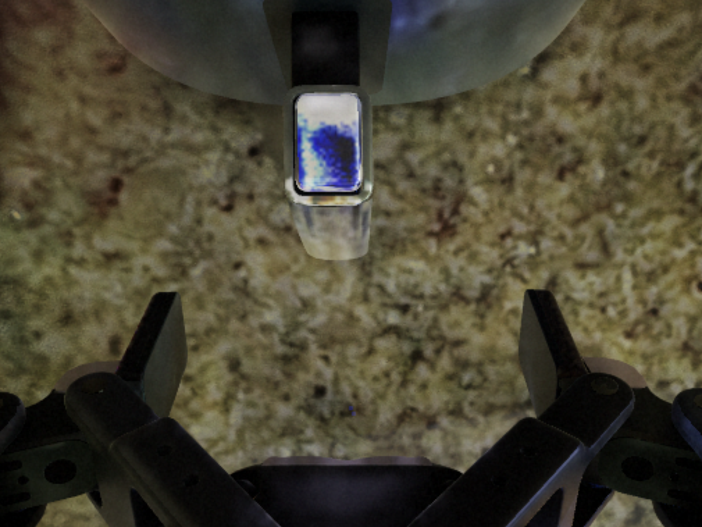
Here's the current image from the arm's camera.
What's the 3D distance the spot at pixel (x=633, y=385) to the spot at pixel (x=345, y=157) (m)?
Around 0.128 m

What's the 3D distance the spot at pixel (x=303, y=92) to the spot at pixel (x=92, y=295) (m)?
Around 0.214 m

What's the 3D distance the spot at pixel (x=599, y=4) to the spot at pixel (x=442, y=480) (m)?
Around 0.362 m

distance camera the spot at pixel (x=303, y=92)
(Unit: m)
Around 0.257 m

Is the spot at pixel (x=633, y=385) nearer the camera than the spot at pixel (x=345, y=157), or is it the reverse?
The spot at pixel (x=633, y=385)

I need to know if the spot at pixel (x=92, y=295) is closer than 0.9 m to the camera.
Yes

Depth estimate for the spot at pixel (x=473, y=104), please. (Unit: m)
Around 0.417 m

